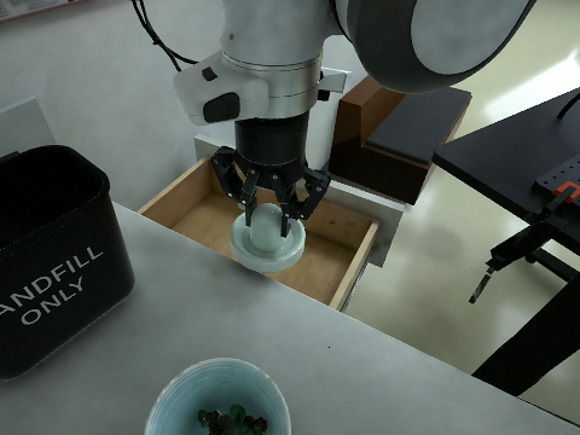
How far from the camera would you say the point at (546, 401) is?
[A] 209.5 cm
[B] 123.3 cm
Answer: B
Estimate, in the real 3D scene, the distance from the point at (544, 399) to the point at (225, 412).
[A] 200.3 cm
[B] 135.5 cm
[C] 62.0 cm
[D] 91.6 cm
Answer: B
How far do you reckon the point at (111, 70) is from the point at (152, 191)?
[A] 26.6 cm
[B] 42.4 cm
Answer: A
